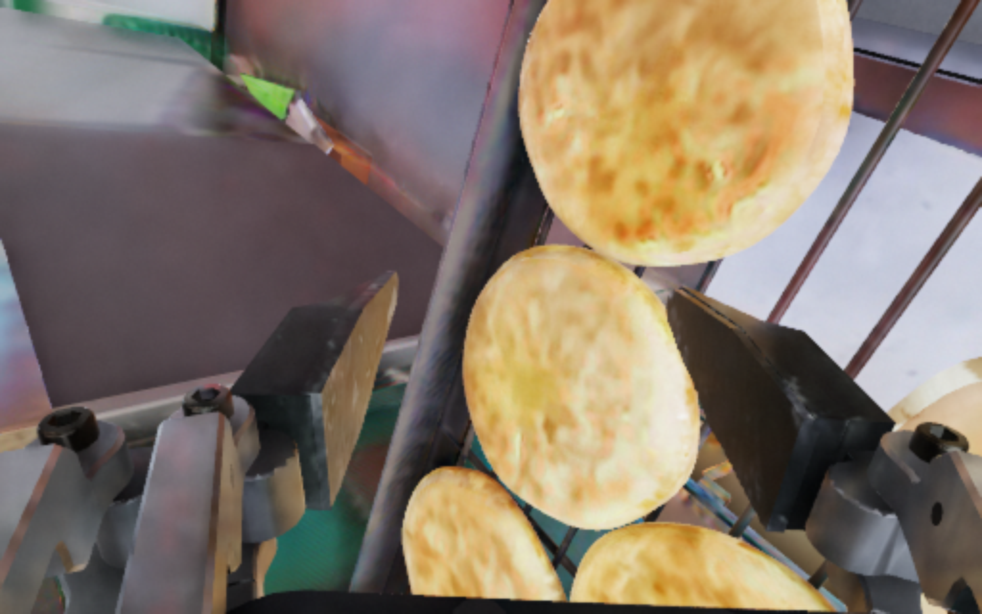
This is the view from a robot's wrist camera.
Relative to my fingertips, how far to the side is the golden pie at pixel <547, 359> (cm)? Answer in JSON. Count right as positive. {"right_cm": 1.2}
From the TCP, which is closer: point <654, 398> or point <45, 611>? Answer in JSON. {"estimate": "point <654, 398>"}
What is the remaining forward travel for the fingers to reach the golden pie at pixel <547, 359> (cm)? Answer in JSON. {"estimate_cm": 7.7}
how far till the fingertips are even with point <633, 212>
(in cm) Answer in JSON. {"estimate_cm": 6.9}
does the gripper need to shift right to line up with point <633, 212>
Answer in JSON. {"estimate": true}
